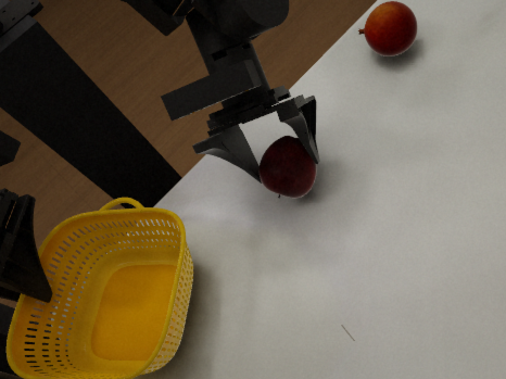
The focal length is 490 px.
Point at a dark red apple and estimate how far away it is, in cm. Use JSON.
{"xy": [288, 159], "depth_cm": 57.7}
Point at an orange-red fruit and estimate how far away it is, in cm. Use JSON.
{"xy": [381, 32], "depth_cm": 64.9}
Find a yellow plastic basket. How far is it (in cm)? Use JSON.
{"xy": [139, 300], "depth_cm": 61.3}
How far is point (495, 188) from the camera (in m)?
0.561
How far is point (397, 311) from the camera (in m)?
0.523
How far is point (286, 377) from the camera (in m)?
0.521
